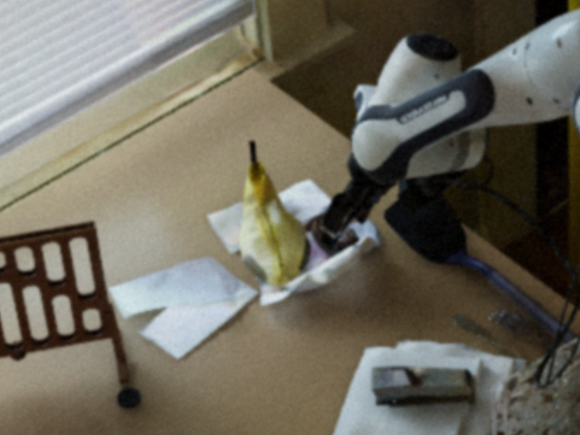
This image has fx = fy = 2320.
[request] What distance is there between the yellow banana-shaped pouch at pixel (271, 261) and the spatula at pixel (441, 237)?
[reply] 0.8 ft
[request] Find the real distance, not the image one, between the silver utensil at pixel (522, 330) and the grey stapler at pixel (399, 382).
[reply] 0.7 ft
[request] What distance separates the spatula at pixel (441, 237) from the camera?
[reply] 10.5 ft
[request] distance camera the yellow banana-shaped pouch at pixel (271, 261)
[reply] 10.3 ft
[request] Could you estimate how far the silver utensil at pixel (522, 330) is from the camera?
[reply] 10.0 ft
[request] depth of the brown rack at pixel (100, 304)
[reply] 9.9 ft
